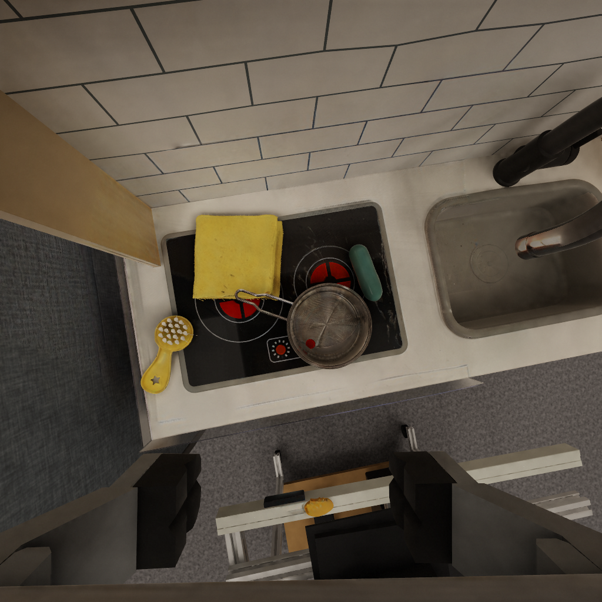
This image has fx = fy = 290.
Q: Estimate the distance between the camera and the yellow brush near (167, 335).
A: Its depth is about 315 millimetres.
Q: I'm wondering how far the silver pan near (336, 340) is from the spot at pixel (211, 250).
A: They're about 187 millimetres apart.
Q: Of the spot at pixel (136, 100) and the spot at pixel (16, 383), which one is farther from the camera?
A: I'd go with the spot at pixel (16, 383).
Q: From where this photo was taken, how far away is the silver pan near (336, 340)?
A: Roughly 351 millimetres.
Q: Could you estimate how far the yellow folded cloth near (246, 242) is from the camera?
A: Its depth is about 346 millimetres.
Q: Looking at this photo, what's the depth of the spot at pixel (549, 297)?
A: About 438 millimetres from the camera.
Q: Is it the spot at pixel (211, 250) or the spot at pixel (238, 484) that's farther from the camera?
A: The spot at pixel (238, 484) is further away.
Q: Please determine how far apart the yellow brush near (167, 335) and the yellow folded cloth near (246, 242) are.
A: My estimate is 139 millimetres.
